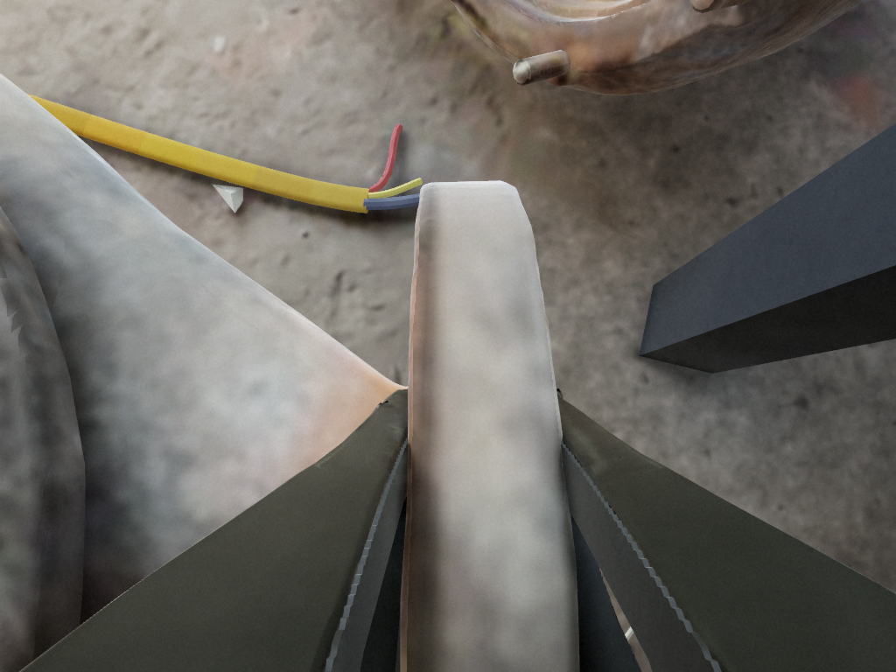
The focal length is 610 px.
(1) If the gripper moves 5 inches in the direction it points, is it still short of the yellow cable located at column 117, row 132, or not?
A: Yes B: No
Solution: A
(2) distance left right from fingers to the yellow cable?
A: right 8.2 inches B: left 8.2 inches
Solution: B
